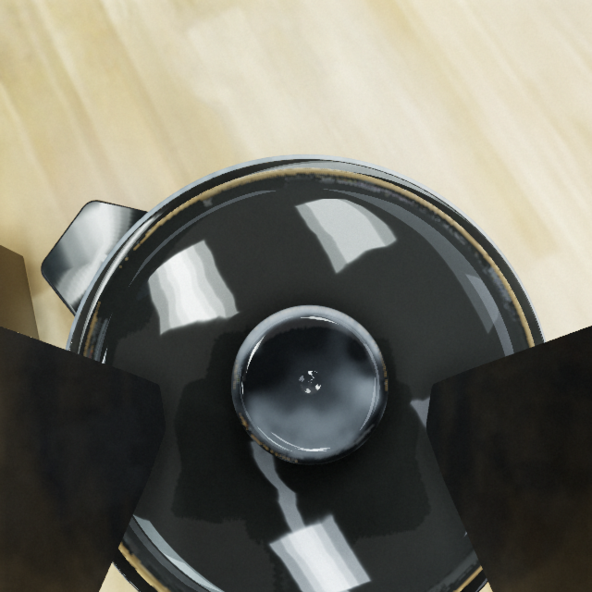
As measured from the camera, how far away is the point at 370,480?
0.348 feet

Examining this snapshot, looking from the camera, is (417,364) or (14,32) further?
(14,32)

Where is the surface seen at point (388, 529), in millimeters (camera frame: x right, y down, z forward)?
(20, 51, 105)

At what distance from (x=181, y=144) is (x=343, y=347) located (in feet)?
0.466

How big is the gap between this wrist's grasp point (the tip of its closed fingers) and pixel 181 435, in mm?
29

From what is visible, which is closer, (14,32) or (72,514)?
(72,514)

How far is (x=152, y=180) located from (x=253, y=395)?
13.5 centimetres

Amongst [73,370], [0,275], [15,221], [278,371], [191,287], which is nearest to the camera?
[73,370]

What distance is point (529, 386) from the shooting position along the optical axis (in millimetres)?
59

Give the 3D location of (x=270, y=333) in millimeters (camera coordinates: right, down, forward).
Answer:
(-5, 7, 96)

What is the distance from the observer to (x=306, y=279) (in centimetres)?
11.5

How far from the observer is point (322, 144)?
0.202 metres

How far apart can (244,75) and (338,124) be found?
0.046 meters

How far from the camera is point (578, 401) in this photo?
0.049 meters

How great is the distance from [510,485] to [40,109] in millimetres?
223

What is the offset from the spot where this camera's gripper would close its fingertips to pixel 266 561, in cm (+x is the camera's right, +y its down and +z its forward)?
(-0.6, 3.5, 0.4)

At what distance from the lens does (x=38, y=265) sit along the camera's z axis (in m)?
0.192

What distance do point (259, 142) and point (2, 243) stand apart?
112 millimetres

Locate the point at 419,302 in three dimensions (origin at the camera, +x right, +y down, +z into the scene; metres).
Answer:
(0.029, 0.002, 0.114)

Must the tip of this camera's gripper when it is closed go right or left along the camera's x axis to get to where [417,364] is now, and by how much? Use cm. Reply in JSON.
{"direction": "right", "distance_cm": 2.8}

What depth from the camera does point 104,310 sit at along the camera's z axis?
0.383 feet

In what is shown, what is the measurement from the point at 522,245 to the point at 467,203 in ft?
0.089

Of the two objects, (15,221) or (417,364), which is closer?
(417,364)

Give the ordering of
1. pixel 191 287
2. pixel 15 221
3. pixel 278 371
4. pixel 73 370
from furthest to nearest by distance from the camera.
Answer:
pixel 15 221 > pixel 191 287 > pixel 278 371 > pixel 73 370

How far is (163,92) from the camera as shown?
207mm

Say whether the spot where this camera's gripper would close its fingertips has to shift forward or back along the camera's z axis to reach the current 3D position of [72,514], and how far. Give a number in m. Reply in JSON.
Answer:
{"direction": "back", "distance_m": 0.037}

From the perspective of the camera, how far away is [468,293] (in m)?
0.116
